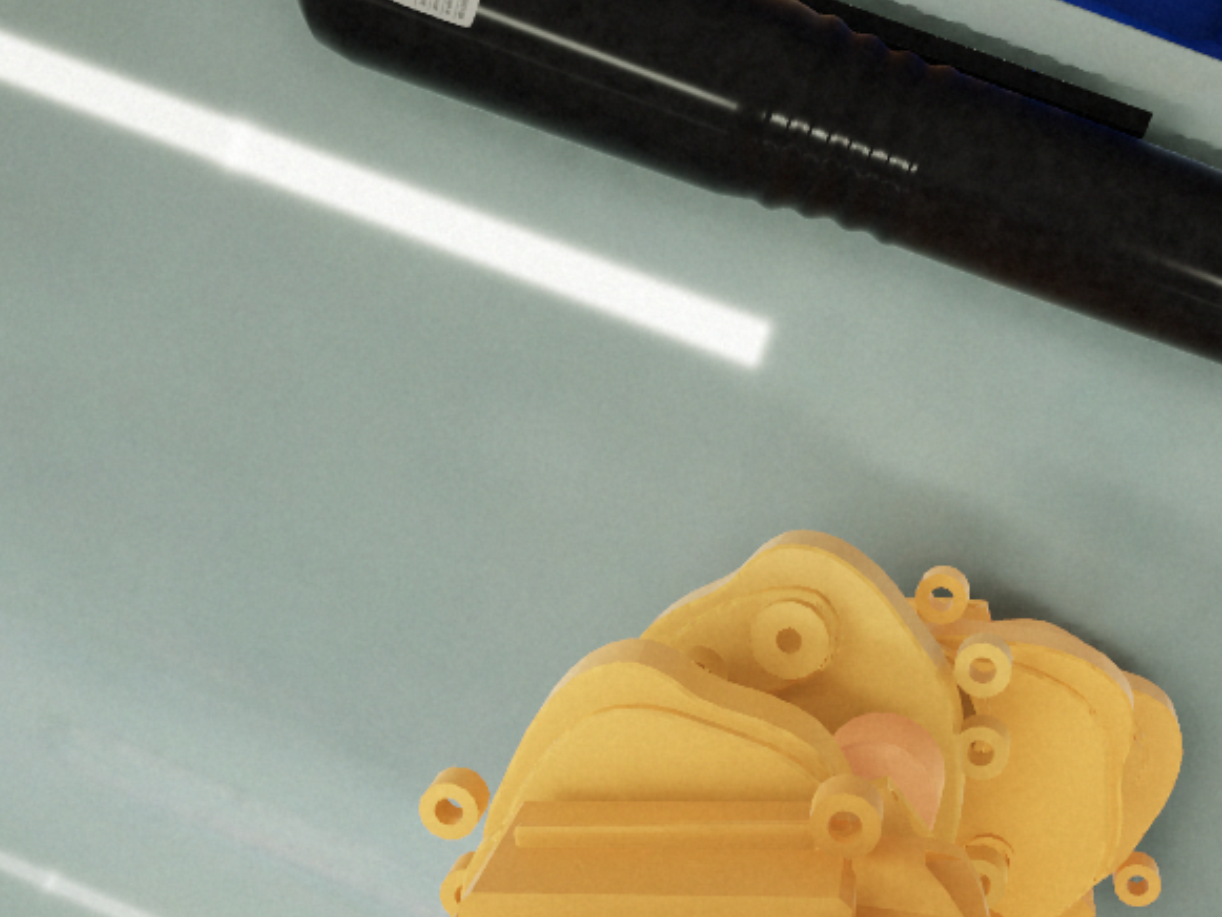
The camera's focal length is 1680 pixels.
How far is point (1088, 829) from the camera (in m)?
0.275
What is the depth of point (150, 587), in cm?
35.9
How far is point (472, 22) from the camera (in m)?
0.279
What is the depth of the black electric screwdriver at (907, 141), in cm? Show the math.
True size ~ 3.6 cm
Endpoints: (873, 239), (943, 38)
Apparent size = sqrt((943 - 873)**2 + (239 - 38)**2) = 213 px
Distance from the camera = focal length * true size / apparent size = 1680 * 3.6 / 213 = 28.4 cm
